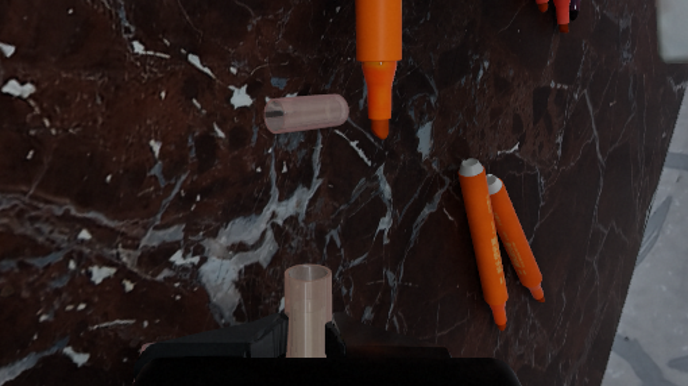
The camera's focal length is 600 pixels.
**Question:** from the fingertips, is the orange pen near (489, 246) under 300 millimeters away
[A] No
[B] Yes
**Answer:** [B]

**Question:** from the fingertips, is the translucent pen cap near (292, 112) under 200 millimeters away
[A] No
[B] Yes
**Answer:** [B]

